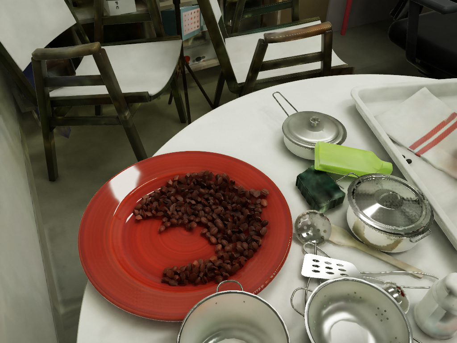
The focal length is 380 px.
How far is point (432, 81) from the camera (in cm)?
69.0
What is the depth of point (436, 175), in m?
0.548
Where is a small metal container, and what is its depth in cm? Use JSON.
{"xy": [362, 312], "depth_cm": 39.0}
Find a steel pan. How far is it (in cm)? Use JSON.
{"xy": [300, 152], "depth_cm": 57.4}
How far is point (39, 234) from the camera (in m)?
1.261
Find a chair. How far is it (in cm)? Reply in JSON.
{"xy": [130, 66], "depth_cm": 148.4}
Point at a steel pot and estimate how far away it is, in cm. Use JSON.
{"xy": [375, 242], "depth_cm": 44.9}
